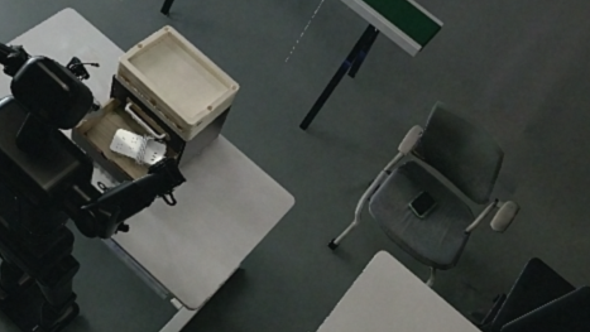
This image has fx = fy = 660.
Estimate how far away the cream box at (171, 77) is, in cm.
225.5
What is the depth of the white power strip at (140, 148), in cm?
238.5
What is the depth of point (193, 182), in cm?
238.9
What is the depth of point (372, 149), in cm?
364.2
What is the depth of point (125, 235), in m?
2.22
